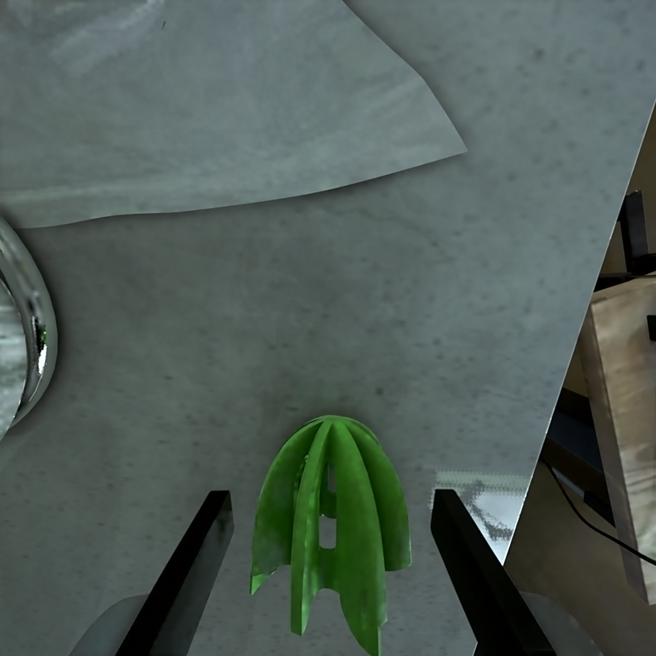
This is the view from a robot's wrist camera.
Q: Compared with point x=433, y=117, is point x=637, y=397 closer to the camera?
A: Nope
Q: Compared with point x=633, y=356, is point x=191, y=539 closer to the camera?
A: Yep
Q: From the camera, how far is point x=319, y=476? Tell me briefly.
A: The camera's distance to point x=319, y=476 comes out to 70 mm.
Q: Checking: how far is point x=145, y=16 from my camera right now? Answer in a sentence.
A: Seen from the camera, point x=145, y=16 lies at a depth of 74 mm.
Q: Depth to point x=398, y=89, please. Tell me briefly.
A: From the lens, point x=398, y=89 is about 65 mm away.
Q: Taking depth into account, what's the distance between point x=398, y=89 and point x=633, y=356? Tell me briefly.
A: The Euclidean distance from point x=398, y=89 to point x=633, y=356 measures 472 mm.
Q: Straight-line distance, point x=319, y=476 to point x=637, y=397? Tell me briefly.
A: Point x=319, y=476 and point x=637, y=397 are 507 mm apart.
Q: Say how far point x=145, y=16 is from point x=191, y=539. Tell me briefly.
A: distance from point x=145, y=16 to point x=191, y=539 is roughly 183 mm
